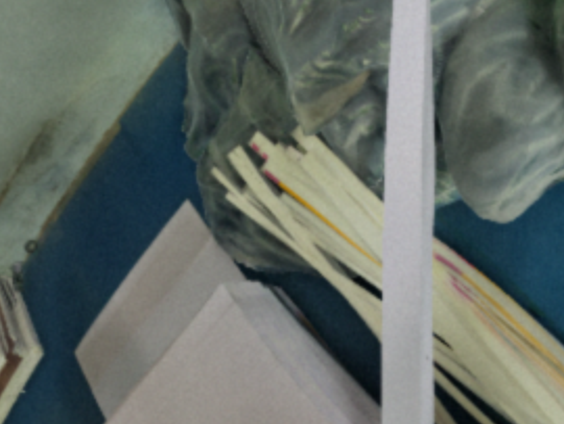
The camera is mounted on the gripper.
- Who is nearer to the camera, the cream strips at (496, 339) or pixel (159, 9)? Use a full sentence.
- Between the cream strips at (496, 339) and pixel (159, 9), the one that comes first in depth is the cream strips at (496, 339).
- Estimate how far from the lens pixel (270, 172) is. Use a full sentence.
- The image puts pixel (270, 172) at a depth of 736 millimetres.
- distance from camera to pixel (504, 412)? Use a full sentence.
- The distance from the camera to pixel (504, 412) is 591 millimetres.
- I want the one farther from the camera, pixel (333, 21) or pixel (13, 170). Use a full sentence.
- Looking at pixel (333, 21) and pixel (13, 170), the one further back is pixel (13, 170).
- How distant is pixel (504, 412) from the cream strips at (496, 339)? Use a full sentence.
- From the cream strips at (496, 339) to pixel (504, 412) it is 89 millimetres.
- depth check: pixel (502, 209) beyond pixel (402, 26)? Yes or no?
- Yes.
- Find the real distance, not the image one, between pixel (159, 9) and pixel (402, 26). Use a full sentence.
- As the crow flies, pixel (159, 9) to pixel (402, 26) is 948 millimetres.
- I need the actual distance from pixel (13, 170) to pixel (502, 209), not the on-screen one. Use a full sentence.
- The segment joining pixel (13, 170) and pixel (502, 209) has a length of 907 millimetres.
